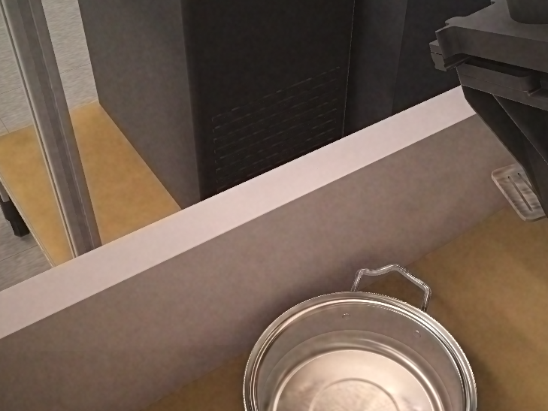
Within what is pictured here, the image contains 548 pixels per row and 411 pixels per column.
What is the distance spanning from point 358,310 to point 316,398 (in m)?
0.044

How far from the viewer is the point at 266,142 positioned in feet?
2.292

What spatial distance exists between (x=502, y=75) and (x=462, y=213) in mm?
155

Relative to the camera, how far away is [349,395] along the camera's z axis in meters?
0.358

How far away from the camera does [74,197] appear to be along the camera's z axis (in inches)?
21.83

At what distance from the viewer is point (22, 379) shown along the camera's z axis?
0.294 m

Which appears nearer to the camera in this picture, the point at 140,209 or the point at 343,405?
the point at 343,405

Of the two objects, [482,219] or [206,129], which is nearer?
[482,219]

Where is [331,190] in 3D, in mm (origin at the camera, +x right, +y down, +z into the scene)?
(24, -6, 329)

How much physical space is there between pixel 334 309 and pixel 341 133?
1.358 ft

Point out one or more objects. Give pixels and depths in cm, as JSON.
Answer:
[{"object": "silver pot", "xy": [346, 352], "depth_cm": 37.4}]

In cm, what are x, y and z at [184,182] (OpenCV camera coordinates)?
(-8.2, -2.1, 73.0)

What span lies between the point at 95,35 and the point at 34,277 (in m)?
0.539

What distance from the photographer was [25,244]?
0.974 m

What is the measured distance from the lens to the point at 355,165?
332 millimetres

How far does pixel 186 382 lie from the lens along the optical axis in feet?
1.187

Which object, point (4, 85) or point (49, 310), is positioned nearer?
point (49, 310)

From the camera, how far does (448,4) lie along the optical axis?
0.640 metres
